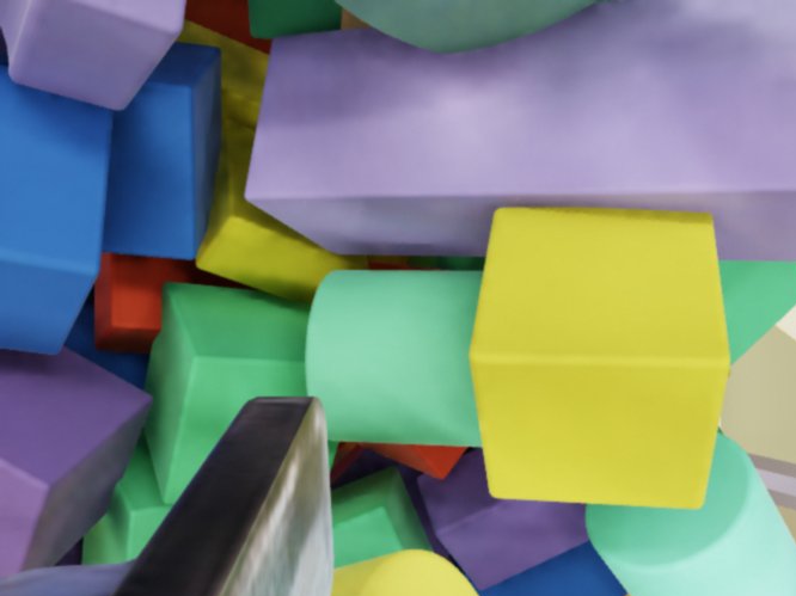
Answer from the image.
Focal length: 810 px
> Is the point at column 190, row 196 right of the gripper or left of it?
left
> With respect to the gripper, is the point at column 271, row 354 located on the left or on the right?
left
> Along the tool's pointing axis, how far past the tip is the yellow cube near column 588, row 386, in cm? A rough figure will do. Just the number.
3
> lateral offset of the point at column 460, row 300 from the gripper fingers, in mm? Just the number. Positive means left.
15
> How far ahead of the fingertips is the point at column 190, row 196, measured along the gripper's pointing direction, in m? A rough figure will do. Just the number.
0.08
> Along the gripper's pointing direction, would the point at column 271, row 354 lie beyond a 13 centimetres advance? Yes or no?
no
